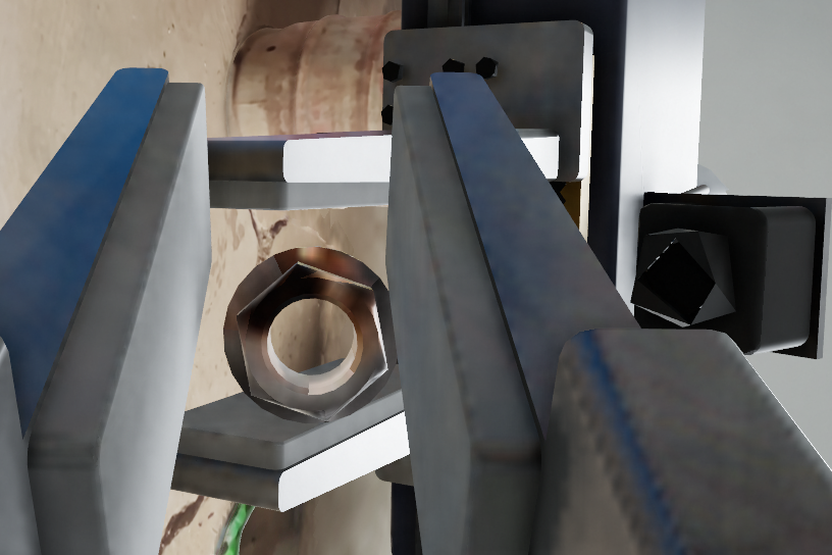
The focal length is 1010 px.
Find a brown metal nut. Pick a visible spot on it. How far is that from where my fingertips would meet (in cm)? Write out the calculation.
Where the fingertips would meet: pixel (299, 175), depth ~ 8.9 cm
Brown metal nut: pixel (257, 351), depth ~ 9.1 cm
Forward = object depth - fingertip depth = 9.1 - 8.9 = 0.2 cm
Right of the fingertips ~ -0.4 cm
Down from the fingertips ~ 1.6 cm
Distance = sqrt(forward**2 + right**2 + down**2) = sqrt(0.2**2 + (-0.4)**2 + 1.6**2) = 1.7 cm
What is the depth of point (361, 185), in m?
0.122
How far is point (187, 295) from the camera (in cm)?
7.4
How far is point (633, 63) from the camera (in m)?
0.189
